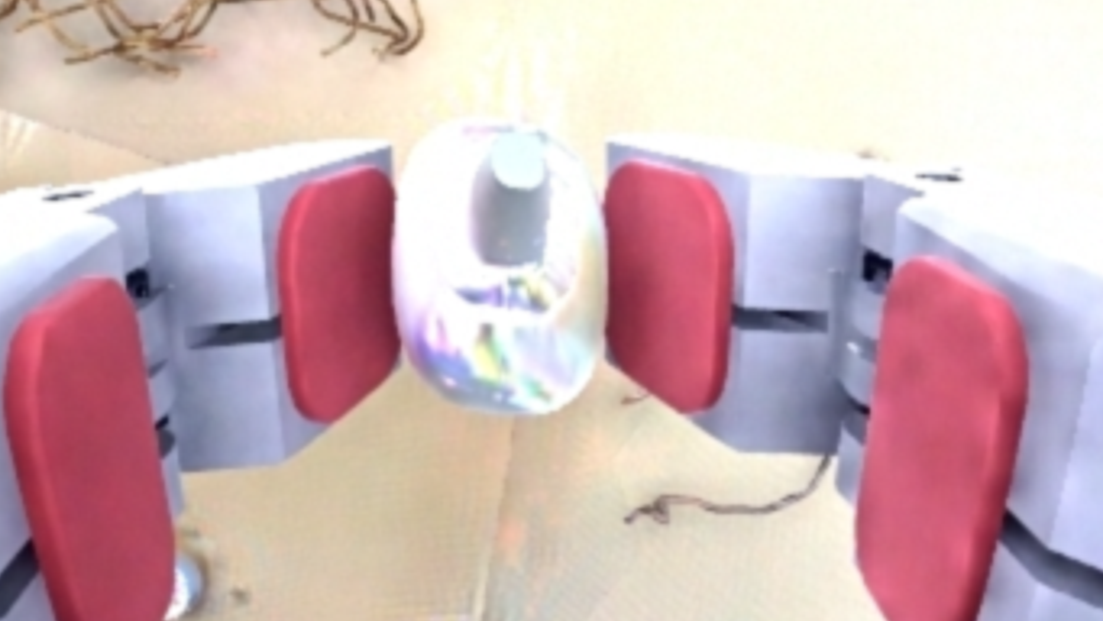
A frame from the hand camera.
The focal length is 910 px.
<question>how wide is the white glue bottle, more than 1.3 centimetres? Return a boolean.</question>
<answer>True</answer>
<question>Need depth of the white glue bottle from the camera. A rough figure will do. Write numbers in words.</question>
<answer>Six centimetres</answer>
